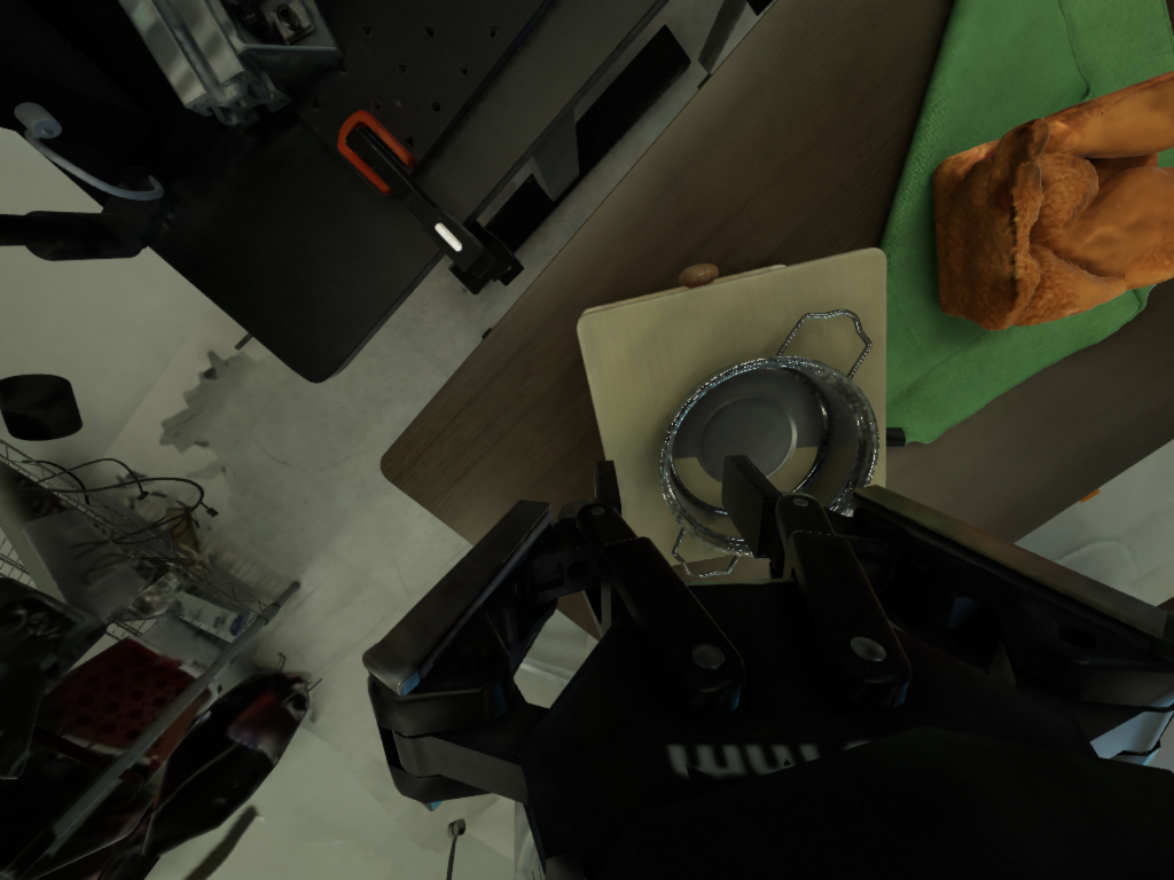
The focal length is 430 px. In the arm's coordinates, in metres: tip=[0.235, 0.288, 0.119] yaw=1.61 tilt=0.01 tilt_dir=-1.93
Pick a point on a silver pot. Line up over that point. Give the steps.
Silver pot: pixel (761, 408)
Spot straight below the gripper: (647, 428)
Error right in the image ≈ 0.058 m
Error up in the image ≈ 0.009 m
Image right, in the arm's axes = (cos(yaw), sin(yaw)) = (cos(1.61), sin(1.61)) = (-0.039, 0.999)
Image up, in the arm's axes = (-sin(yaw), cos(yaw)) = (-0.999, -0.039)
Move = error right * image right + error up * image up = 0.058 * (-0.039, 0.999) + 0.009 * (-0.999, -0.039) = (-0.011, 0.058) m
Target = tip + move = (0.235, 0.288) + (-0.011, 0.058) = (0.224, 0.346) m
Length of the move = sqrt((-0.011)^2 + 0.058^2) = 0.059 m
Lined up to begin with (within 0.02 m)? 0.059 >= 0.02, so no
